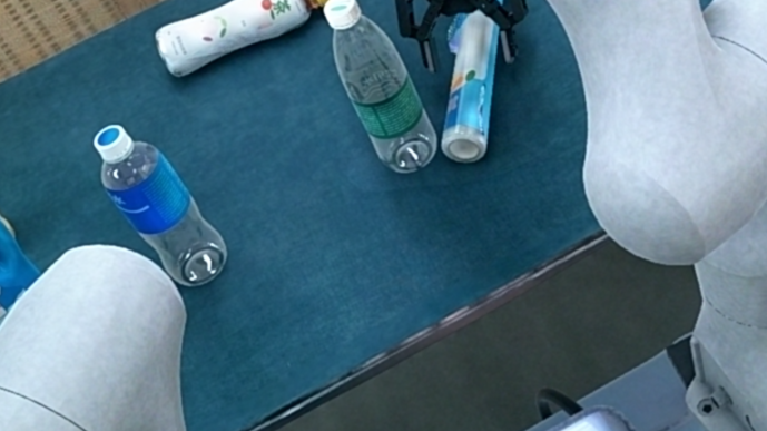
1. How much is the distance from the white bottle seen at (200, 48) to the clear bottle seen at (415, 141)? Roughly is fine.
Roughly 0.4 metres.
